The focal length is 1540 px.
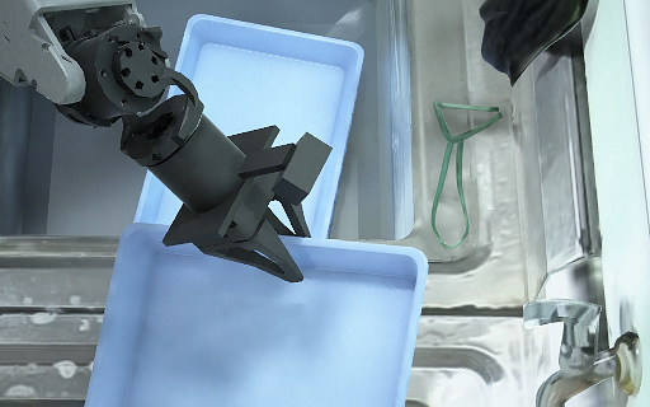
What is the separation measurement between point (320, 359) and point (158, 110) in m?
0.227

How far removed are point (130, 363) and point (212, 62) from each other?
1.781 ft

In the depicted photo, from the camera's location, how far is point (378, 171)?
1.687 m

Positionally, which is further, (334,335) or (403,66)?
(403,66)

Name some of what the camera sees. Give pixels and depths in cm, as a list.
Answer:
- chrome tap (599, 368): 111.3 cm
- green peeler (458, 169): 140.0 cm

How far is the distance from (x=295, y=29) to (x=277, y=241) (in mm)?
690

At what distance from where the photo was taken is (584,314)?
1.102m

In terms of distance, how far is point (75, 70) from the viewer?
1.045 meters

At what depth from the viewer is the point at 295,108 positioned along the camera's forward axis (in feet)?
5.595

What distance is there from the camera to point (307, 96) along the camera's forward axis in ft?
5.621

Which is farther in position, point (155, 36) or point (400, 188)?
point (400, 188)

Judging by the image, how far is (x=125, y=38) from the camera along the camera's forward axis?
1.056m

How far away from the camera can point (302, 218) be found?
1168 millimetres

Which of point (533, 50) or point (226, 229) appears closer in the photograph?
point (226, 229)

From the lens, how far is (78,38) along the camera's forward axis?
1089 millimetres

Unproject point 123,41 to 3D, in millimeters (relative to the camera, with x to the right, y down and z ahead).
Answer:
(-138, -111, 1055)

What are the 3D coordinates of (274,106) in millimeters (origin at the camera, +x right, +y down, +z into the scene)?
(-56, -108, 1706)

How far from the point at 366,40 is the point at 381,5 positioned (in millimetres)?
64
